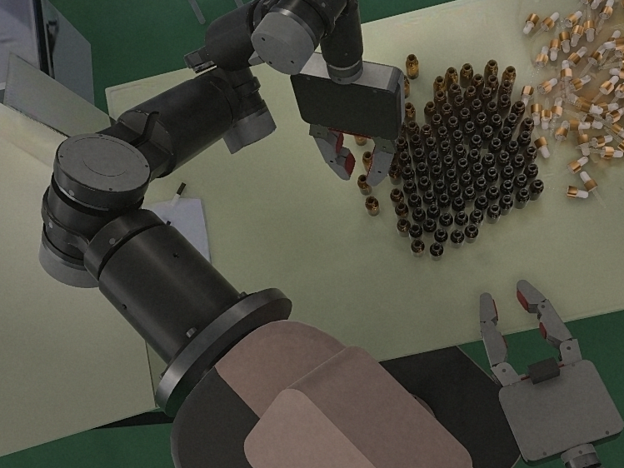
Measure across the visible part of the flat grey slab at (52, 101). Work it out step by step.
Physical size ≈ 8.4 cm
Edges: (38, 123), (63, 85)
Size in the image = sqrt((63 - 38)^2 + (123 - 85)^2) = 45 px
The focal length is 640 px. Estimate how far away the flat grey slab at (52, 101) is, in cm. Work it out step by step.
Depth = focal length * physical size / size in the image = 640 * 8.4 / 45 = 119.5 cm
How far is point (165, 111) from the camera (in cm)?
71.2
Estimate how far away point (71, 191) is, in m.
0.633
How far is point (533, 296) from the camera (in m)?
1.007
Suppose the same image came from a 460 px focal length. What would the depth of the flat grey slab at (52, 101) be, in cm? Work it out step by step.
Depth = focal length * physical size / size in the image = 460 * 8.4 / 45 = 85.9 cm
